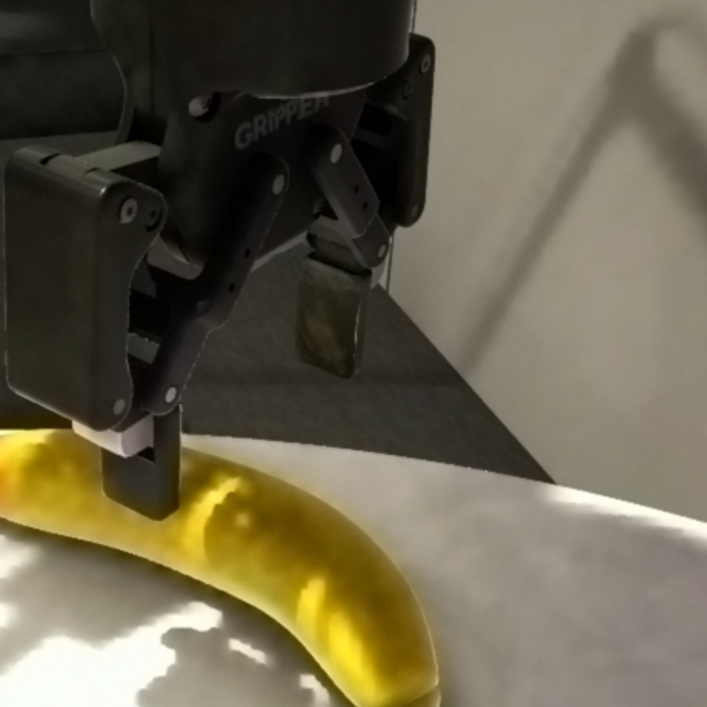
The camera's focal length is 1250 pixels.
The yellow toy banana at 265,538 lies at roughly 35.7 cm from the camera.
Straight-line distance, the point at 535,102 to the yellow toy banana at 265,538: 131.9 cm.
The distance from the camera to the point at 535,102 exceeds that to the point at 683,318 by 22.1 cm.
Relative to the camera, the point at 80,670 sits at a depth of 35.4 cm.
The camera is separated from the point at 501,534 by 42.0 cm.
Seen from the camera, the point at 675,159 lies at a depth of 135.7 cm.
